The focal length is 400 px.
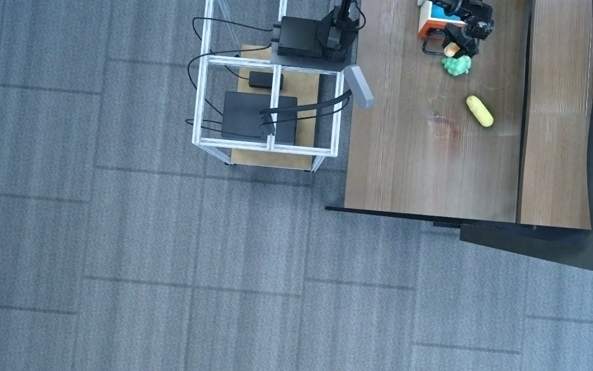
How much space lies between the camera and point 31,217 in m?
1.835

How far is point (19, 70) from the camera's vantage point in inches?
73.35

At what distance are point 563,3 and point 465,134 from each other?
0.391 m

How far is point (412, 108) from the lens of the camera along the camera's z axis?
3.723 feet

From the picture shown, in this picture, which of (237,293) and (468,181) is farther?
(237,293)

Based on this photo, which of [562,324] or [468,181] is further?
[562,324]

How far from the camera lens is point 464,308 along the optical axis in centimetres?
182.5

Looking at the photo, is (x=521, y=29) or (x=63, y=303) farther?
(x=63, y=303)

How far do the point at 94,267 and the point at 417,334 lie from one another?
4.880ft

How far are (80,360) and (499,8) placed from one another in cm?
211.2

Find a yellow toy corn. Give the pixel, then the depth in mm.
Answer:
(486,117), 1102 mm

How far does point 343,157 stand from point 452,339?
37.60 inches

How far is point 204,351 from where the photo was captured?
181.3cm

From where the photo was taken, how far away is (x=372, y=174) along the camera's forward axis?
1.127m

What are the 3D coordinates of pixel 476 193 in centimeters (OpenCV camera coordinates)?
(50.0, 2.3, 112.5)

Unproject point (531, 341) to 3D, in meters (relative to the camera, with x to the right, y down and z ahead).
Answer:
(1.059, 0.702, 1.819)

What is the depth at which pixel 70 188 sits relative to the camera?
1841 mm

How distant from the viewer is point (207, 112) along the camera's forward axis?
6.096 feet
